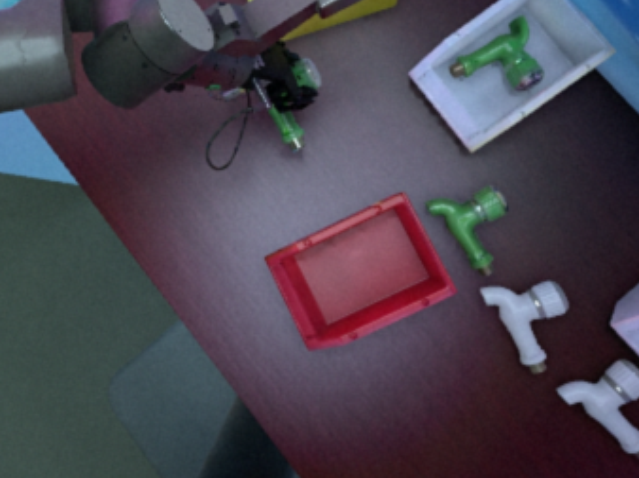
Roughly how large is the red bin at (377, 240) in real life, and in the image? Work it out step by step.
True span ≈ 18.4 cm
Opposite edges: (287, 309), (430, 241)
Span in pixels = √((430 − 287)² + (309 − 241)²) = 158 px
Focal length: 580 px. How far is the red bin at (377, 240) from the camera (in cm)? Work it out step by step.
Depth = focal length × true span ÷ span in pixels = 580 × 18.4 ÷ 158 = 67.5 cm
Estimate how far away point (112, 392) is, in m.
1.215
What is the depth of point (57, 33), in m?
0.385
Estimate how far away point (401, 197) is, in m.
0.640
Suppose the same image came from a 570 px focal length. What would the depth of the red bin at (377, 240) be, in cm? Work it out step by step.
Depth = focal length × true span ÷ span in pixels = 570 × 18.4 ÷ 158 = 66.4 cm
